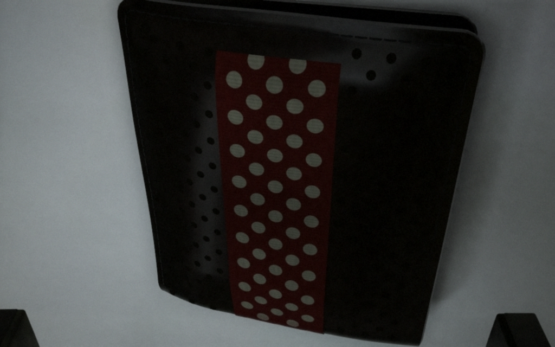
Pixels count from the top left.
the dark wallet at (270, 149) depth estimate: 0.14 m
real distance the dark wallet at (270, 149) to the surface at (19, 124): 0.10 m
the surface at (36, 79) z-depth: 0.18 m
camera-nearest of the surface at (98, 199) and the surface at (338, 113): the surface at (338, 113)
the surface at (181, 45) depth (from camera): 0.14 m
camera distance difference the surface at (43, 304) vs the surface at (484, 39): 0.12 m
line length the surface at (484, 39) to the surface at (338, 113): 0.04 m
